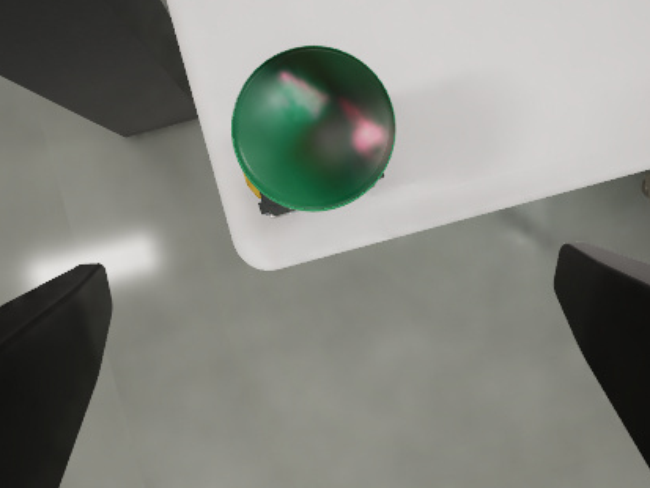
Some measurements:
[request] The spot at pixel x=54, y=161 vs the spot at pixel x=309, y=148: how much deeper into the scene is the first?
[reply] 859 mm
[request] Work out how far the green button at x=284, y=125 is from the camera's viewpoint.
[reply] 136 mm
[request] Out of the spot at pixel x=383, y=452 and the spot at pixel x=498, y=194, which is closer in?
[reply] the spot at pixel x=498, y=194
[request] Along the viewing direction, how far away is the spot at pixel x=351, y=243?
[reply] 221 mm
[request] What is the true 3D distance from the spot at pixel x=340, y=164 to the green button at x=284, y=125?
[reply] 16 mm
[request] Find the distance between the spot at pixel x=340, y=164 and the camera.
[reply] 137 mm
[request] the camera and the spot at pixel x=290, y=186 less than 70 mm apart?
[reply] no
